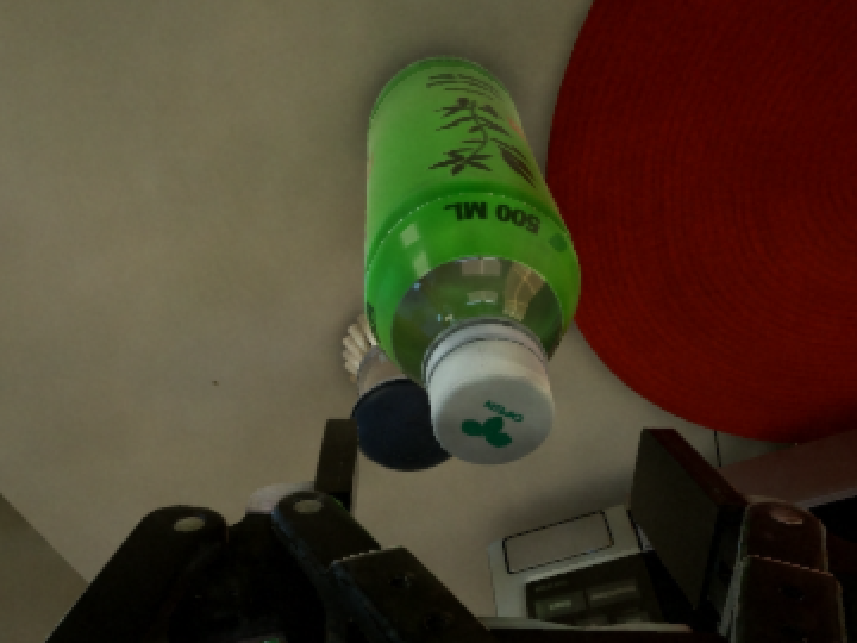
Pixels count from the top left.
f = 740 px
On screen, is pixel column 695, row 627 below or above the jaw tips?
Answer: below
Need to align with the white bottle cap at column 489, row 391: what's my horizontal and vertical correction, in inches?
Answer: 0.0 inches left; 0.5 inches up
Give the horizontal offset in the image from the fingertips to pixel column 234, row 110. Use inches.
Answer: 3.6 inches left
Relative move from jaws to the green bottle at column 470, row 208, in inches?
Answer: 0.1 inches left; 2.0 inches up; 1.9 inches forward
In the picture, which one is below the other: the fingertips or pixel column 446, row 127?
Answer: the fingertips
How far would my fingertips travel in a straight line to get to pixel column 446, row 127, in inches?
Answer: 5.1 inches
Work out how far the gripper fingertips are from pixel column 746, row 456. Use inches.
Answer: 14.2 inches
